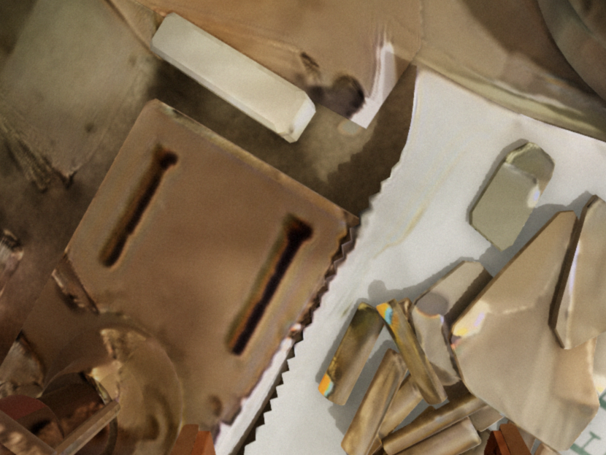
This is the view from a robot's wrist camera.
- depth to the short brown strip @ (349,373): 24.9 cm
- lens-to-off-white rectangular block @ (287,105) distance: 25.4 cm
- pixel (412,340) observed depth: 22.6 cm
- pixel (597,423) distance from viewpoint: 21.9 cm
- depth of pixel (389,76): 26.5 cm
